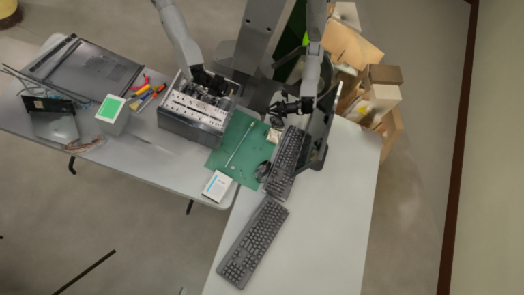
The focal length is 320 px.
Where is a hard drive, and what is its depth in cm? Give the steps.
Position in the image: (214, 191)
Endpoints: (209, 199), (224, 174)
Size in the image = √((224 − 209)² + (199 − 174)²) = 29 px
Physical size ≈ 14.9 cm
Depth = focal length × physical size / size in the image = 320 × 14.9 / 29 = 164.4 cm
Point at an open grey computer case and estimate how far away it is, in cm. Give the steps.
Position in the image: (190, 118)
Endpoints: (166, 92), (230, 119)
Size in the image = √((230 − 166)² + (119 − 92)²) = 69 px
Physical size ≈ 34.4 cm
Depth = focal length × physical size / size in the image = 320 × 34.4 / 69 = 159.5 cm
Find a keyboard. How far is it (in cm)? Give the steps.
Position in the image: (250, 249)
Endpoints: (228, 281), (279, 204)
Size in the image = √((279 − 228)² + (281 − 204)²) = 92 px
Physical size ≈ 44.7 cm
Depth = focal length × physical size / size in the image = 320 × 44.7 / 92 = 155.5 cm
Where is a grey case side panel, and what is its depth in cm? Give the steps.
Position in the image: (110, 73)
Endpoints: (60, 59), (129, 88)
Size in the image = √((129 − 60)² + (88 − 59)²) = 75 px
Physical size ≈ 37.9 cm
Depth = focal length × physical size / size in the image = 320 × 37.9 / 75 = 161.7 cm
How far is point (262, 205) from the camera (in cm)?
163.7
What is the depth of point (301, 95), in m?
1.704
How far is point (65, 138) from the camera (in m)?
1.502
